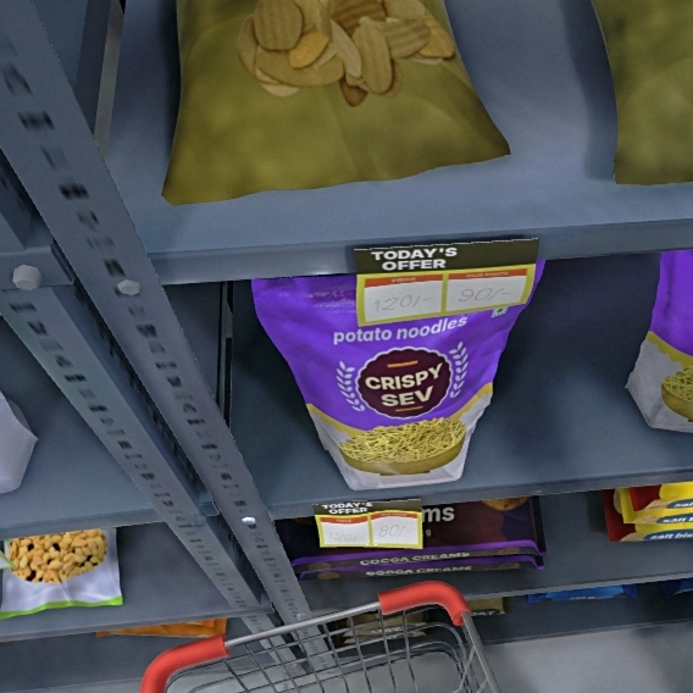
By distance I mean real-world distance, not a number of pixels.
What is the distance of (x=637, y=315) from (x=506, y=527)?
12.89 inches

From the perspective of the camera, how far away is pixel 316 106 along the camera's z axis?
1.618 feet

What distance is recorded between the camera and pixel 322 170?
19.50 inches

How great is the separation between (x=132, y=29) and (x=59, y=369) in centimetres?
21.9

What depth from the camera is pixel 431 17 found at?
51.3 cm

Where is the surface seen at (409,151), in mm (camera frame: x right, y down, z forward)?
(37, -111, 495)

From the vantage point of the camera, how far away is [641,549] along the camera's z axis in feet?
3.671

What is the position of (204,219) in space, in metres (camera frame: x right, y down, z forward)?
(-0.077, -0.070, 0.485)

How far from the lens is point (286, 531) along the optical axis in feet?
3.525

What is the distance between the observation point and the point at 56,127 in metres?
0.376

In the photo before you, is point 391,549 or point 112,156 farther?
point 391,549

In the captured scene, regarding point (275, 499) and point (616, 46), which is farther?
point (275, 499)

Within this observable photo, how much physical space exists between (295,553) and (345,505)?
0.925ft

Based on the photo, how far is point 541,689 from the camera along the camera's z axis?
58.47 inches

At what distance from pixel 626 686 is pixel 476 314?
1.153 metres

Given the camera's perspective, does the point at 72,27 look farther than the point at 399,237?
Yes

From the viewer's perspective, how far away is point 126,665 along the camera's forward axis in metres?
1.431
